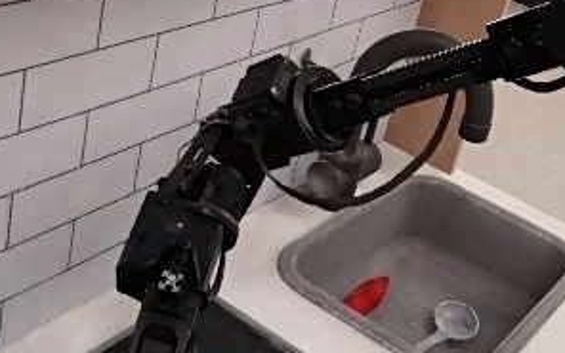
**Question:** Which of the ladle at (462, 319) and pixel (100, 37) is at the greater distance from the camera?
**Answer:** The ladle at (462, 319).

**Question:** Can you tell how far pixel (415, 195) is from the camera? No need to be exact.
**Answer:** Around 85 cm.

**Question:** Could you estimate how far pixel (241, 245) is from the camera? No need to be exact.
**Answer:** Around 71 cm.

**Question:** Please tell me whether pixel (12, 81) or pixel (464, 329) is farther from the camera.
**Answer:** Pixel (464, 329).

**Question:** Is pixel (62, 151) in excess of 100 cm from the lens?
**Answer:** No.

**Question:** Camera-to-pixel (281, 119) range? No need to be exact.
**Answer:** Around 51 cm.

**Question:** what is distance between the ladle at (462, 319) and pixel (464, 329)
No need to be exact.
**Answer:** Around 1 cm.

